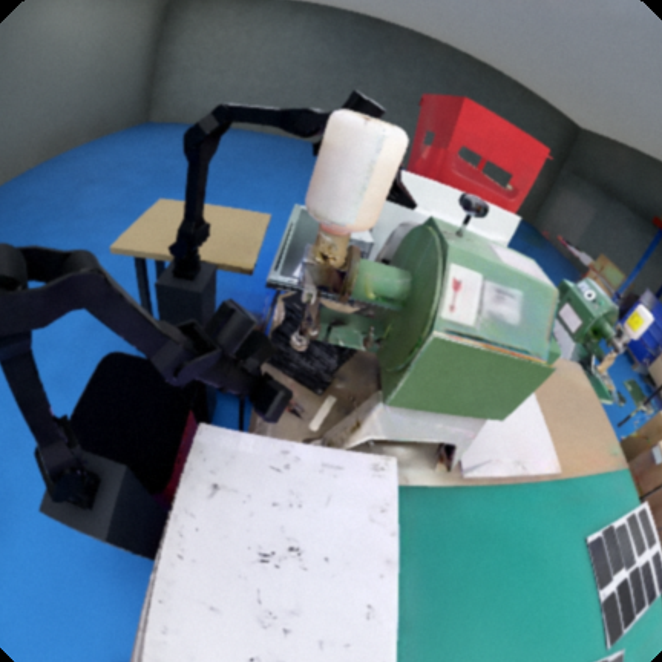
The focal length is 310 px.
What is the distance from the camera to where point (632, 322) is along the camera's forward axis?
930mm

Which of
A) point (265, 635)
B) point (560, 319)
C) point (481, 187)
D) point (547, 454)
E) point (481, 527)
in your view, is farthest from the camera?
point (560, 319)

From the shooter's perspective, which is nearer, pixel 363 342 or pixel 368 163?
pixel 368 163

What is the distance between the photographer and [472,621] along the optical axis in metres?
0.342

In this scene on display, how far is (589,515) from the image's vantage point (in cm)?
53.5

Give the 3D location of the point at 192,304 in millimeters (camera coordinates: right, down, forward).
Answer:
(-377, -74, 795)

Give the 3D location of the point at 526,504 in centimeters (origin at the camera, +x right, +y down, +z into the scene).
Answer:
(44.6, 39.6, 54.2)

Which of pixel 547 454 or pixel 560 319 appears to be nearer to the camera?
pixel 547 454

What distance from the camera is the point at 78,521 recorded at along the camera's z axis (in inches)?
12.46

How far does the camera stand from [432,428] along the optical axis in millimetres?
516

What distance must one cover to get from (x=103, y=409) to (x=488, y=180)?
1307 mm

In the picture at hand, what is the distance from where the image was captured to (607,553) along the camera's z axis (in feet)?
1.449

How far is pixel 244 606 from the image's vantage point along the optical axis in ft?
0.938

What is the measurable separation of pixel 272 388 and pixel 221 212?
99.5 centimetres

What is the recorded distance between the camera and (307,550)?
0.366 meters

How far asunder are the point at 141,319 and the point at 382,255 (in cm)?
44.3

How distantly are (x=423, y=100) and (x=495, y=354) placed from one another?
105.7 centimetres
